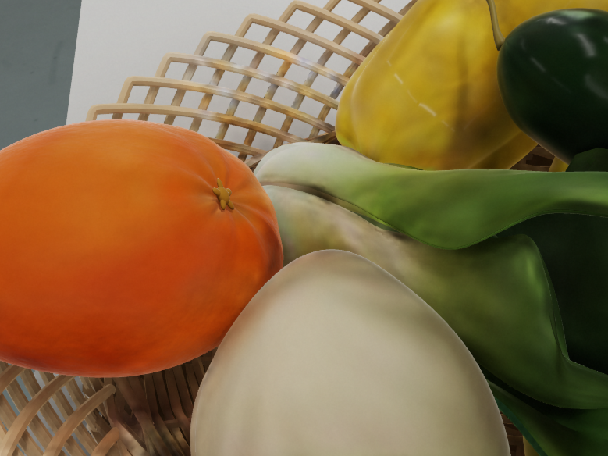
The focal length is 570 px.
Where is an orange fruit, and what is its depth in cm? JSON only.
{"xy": [84, 282], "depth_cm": 10.8}
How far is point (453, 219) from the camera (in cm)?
13.3
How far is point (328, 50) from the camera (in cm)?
22.4
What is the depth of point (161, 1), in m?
0.383
